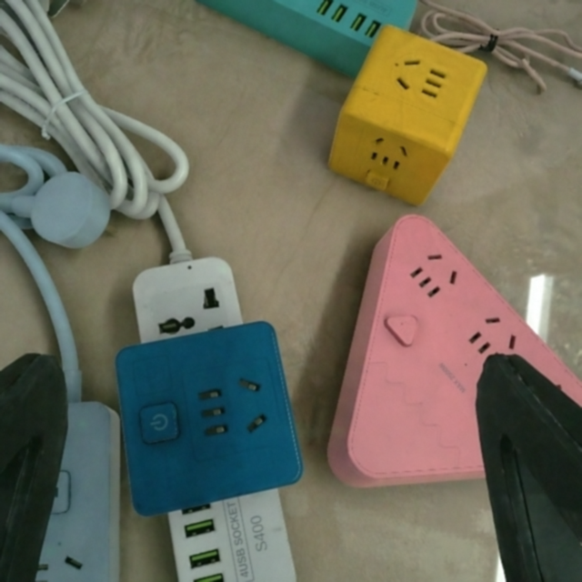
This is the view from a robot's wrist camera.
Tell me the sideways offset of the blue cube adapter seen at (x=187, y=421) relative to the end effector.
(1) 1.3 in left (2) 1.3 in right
(1) 1.3 in left

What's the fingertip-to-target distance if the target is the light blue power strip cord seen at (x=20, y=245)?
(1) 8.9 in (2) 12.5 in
(1) 8.9 in

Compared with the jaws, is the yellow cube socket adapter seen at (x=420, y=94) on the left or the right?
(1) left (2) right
(2) right

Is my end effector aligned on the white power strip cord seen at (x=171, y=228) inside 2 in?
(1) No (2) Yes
(1) No

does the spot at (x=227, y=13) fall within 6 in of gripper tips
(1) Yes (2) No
(2) No

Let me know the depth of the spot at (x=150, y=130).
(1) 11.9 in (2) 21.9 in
(1) 11.9 in

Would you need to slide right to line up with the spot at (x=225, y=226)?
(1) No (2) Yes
(1) No

